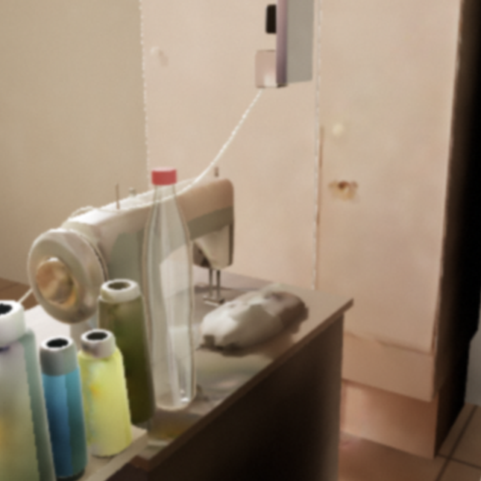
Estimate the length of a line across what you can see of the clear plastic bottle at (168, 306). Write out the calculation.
Physical size ≈ 31.5 cm
Edges: (165, 167), (171, 410)
Apparent size = √((171 - 165)² + (410 - 167)²) = 243 px
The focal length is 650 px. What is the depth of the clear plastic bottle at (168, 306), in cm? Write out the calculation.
Depth = focal length · physical size / apparent size = 650 · 31.5 / 243 = 84.3 cm
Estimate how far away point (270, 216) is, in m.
1.912
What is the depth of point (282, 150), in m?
1.840
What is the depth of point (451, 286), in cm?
178.1
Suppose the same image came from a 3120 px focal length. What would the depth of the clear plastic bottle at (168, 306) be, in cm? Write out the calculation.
Depth = focal length · physical size / apparent size = 3120 · 31.5 / 243 = 404.4 cm
